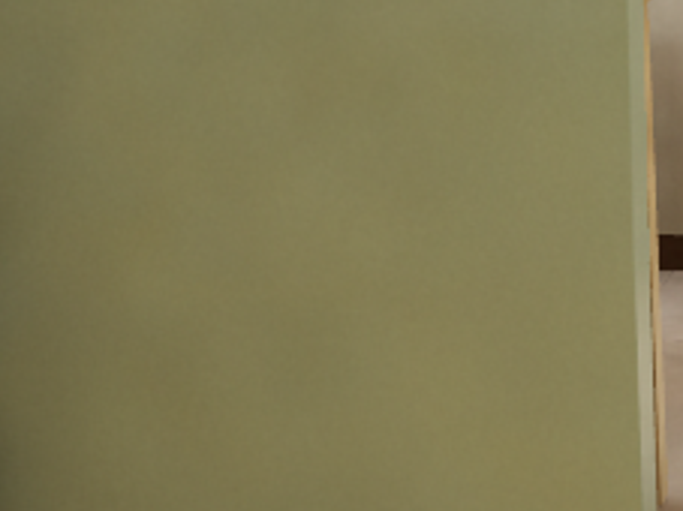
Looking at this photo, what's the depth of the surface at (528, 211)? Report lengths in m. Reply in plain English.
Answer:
The surface at (528, 211) lies at roughly 3.74 m from the camera.
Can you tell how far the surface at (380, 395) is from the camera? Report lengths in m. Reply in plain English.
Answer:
Along the camera's viewing axis, the surface at (380, 395) is 3.87 m out.
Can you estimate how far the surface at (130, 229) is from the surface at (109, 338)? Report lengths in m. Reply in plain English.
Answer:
Straight-line distance, the surface at (109, 338) to the surface at (130, 229): 0.17 m.
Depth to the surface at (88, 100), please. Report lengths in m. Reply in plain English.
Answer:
From where the picture was taken, the surface at (88, 100) is about 3.89 m away.
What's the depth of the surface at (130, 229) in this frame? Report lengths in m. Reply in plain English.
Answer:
The surface at (130, 229) has a depth from the camera of 3.92 m.
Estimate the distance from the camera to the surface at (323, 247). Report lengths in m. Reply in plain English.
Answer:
The surface at (323, 247) appears at a camera distance of 3.84 m.
